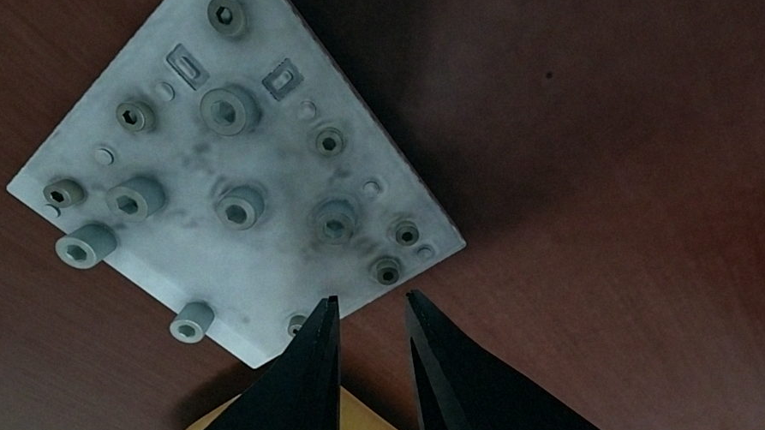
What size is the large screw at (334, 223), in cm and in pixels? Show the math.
Actual size ≈ 1.4 cm
Endpoints: (334, 200), (334, 244)
Size in the image = 244 - 200 = 44 px
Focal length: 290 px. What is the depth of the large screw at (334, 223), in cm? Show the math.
Depth = focal length · actual size / size in the image = 290 · 1.4 / 44 = 9.2 cm
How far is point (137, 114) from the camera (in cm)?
8.0
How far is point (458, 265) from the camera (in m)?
0.149
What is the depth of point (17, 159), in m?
0.127
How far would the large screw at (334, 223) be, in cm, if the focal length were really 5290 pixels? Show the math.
Depth = focal length · actual size / size in the image = 5290 · 1.4 / 44 = 168.3 cm
